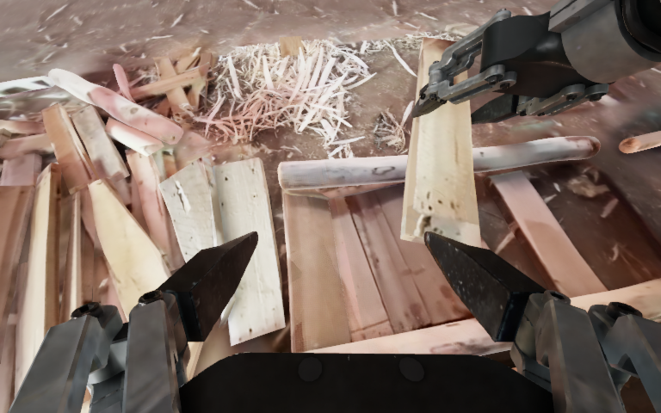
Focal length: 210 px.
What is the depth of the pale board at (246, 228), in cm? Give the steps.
True size ≈ 24.3 cm
Edges: (240, 161), (258, 336)
Size in the image = √((258 - 240)² + (336 - 161)²) = 176 px
Depth = focal length · true size / size in the image = 210 · 24.3 / 176 = 29.0 cm
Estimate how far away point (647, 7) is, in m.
0.085
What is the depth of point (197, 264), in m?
0.080
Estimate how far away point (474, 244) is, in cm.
16.8
